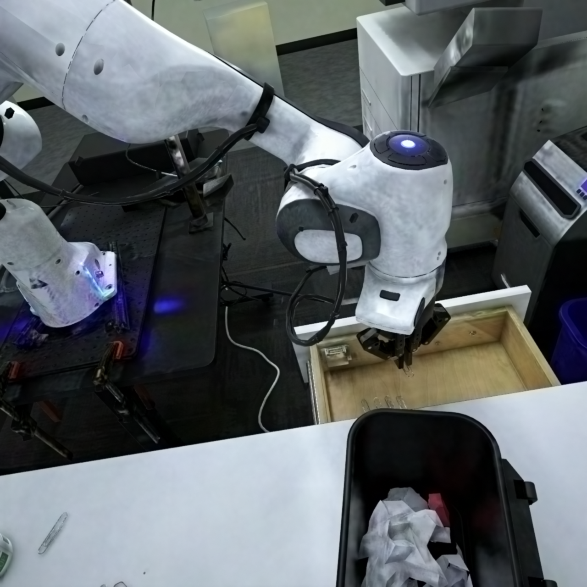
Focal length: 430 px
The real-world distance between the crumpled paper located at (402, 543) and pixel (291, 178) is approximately 0.36 m.
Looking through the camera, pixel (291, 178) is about 0.44 m away.
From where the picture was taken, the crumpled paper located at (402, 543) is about 0.38 m away.
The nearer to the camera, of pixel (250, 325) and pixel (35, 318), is pixel (35, 318).
